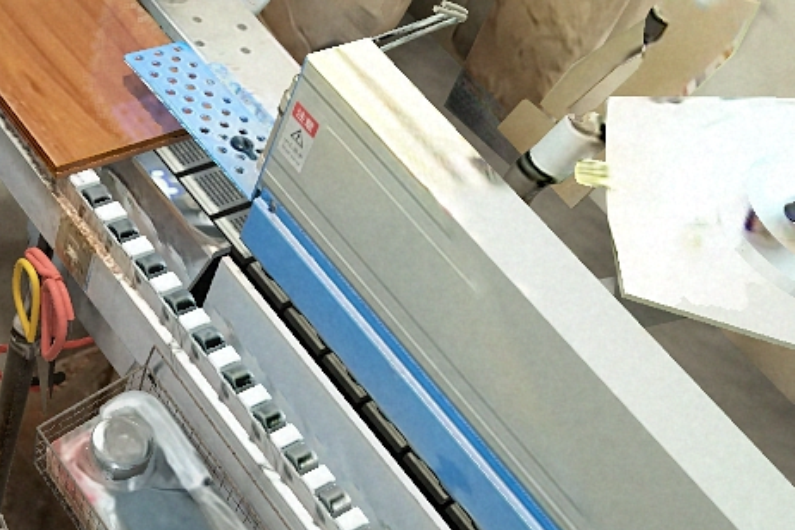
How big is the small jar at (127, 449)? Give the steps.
Actual span ~ 6.2 cm
Endpoints: (88, 449), (153, 449)
Span in the image = 153 - 88 = 65 px
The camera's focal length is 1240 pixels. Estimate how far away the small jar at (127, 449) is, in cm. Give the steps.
Depth = focal length * actual span / span in the image = 1240 * 6.2 / 65 = 118.3 cm
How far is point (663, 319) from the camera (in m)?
1.516
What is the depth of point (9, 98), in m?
1.261
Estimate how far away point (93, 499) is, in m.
1.182
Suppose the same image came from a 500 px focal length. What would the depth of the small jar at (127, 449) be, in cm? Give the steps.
Depth = focal length * actual span / span in the image = 500 * 6.2 / 65 = 47.7 cm
